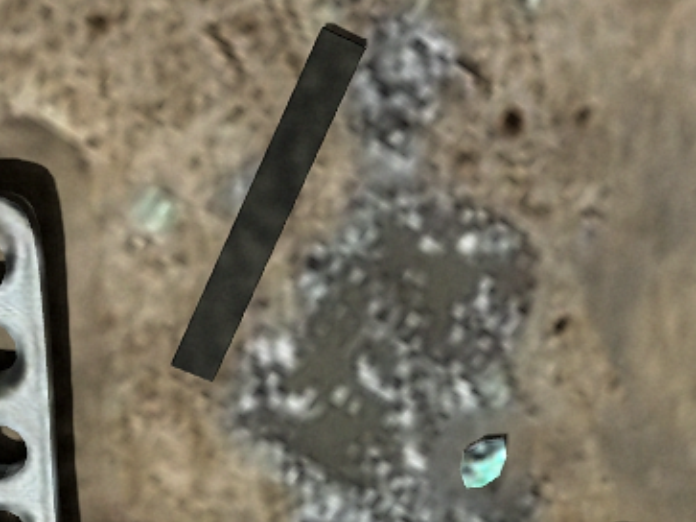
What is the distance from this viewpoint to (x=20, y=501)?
224 mm

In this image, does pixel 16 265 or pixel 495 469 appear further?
pixel 495 469

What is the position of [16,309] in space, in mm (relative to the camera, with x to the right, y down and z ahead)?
(-73, 11, 214)

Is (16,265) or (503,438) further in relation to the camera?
(503,438)

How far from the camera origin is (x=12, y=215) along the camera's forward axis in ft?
0.686

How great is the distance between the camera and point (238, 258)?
0.224 m

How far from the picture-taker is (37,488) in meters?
0.224

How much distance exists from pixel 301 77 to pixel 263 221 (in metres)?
0.033

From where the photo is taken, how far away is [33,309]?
0.215m

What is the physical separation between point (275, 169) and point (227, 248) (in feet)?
0.069

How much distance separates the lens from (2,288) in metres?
0.212

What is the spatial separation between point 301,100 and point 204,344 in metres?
0.060

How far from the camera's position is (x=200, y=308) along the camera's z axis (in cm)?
22.5

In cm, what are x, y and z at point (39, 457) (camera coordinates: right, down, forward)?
(-7.1, 4.5, 22.3)

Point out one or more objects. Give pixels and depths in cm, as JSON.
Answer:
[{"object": "pale turquoise gasket scrap", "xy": [486, 457], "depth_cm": 24.2}]

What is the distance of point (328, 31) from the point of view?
8.46 inches

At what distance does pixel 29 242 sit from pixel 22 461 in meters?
0.055
